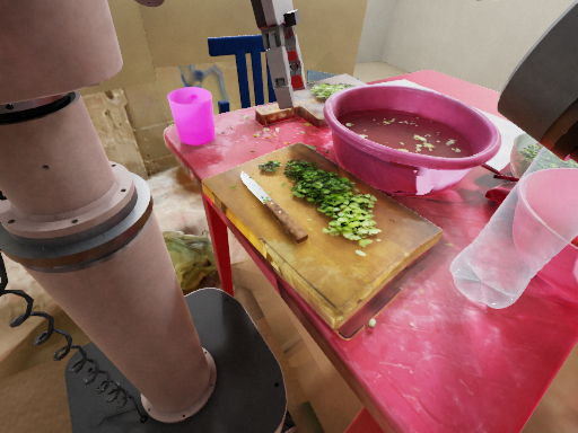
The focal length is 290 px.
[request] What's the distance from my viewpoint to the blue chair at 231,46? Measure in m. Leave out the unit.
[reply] 1.245
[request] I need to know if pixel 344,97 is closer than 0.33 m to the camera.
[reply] No.
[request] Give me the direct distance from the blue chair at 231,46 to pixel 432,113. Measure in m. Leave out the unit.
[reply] 0.937
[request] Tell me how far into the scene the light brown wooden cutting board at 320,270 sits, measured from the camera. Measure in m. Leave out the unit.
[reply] 0.396
